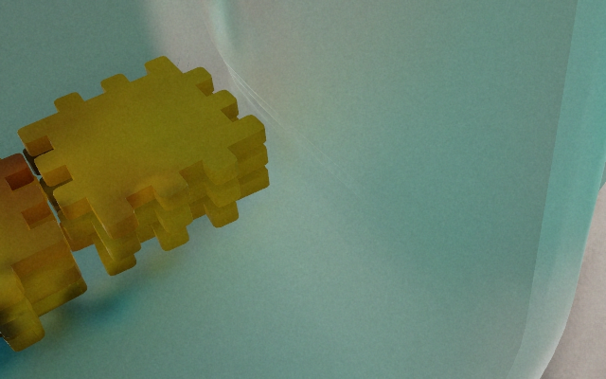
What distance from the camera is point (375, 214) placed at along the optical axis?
125 mm

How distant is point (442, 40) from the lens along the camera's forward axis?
82 mm

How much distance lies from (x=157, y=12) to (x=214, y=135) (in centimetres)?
5.2

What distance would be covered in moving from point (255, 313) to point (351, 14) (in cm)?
6.8

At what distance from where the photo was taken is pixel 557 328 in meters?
0.098

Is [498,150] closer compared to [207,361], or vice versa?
[498,150]

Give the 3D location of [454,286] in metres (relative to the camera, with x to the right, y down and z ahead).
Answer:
(0.028, 0.018, 0.108)

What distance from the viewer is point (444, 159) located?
94mm

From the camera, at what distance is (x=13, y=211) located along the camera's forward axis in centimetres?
13.4

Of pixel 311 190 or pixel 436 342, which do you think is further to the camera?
pixel 311 190

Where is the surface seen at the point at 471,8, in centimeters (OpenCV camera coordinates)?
(2.1, -2.3, 7.4)

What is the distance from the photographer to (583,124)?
7.0 centimetres

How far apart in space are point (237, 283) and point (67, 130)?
62 mm

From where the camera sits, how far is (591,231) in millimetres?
147

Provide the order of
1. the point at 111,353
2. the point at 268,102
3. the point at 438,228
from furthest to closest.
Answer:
the point at 268,102 > the point at 111,353 > the point at 438,228

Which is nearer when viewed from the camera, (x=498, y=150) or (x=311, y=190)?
(x=498, y=150)

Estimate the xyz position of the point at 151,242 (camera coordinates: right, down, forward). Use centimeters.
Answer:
(-3.8, 1.3, 14.7)

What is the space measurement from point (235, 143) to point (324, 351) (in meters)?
0.056

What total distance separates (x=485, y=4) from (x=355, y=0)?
0.029m

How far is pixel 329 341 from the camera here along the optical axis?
122 millimetres

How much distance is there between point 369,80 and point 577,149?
0.040 m

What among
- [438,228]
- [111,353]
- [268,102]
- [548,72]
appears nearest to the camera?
[548,72]

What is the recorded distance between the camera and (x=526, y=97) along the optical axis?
73 millimetres
